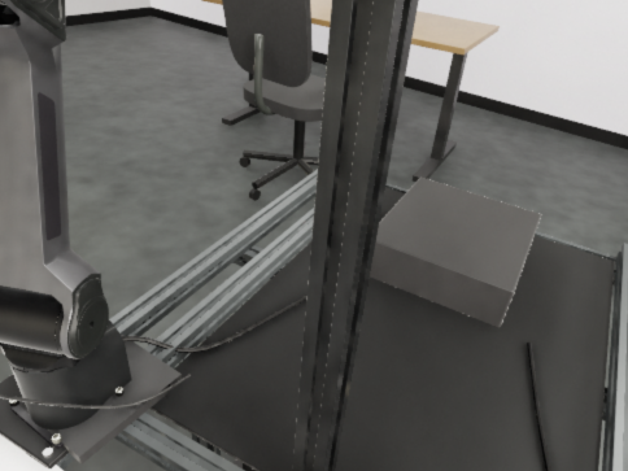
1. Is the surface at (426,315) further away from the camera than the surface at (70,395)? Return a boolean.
true
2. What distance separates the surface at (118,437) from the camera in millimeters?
Its depth is about 555 millimetres.
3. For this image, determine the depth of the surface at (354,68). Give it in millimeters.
About 234 millimetres.
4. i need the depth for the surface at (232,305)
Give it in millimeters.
Its depth is about 701 millimetres.
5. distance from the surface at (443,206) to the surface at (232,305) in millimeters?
Around 401 millimetres.
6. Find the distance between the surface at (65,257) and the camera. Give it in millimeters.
Roughly 430 millimetres.
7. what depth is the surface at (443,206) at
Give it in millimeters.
Roughly 852 millimetres.
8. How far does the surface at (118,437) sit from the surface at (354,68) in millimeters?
I'd say 504 millimetres.
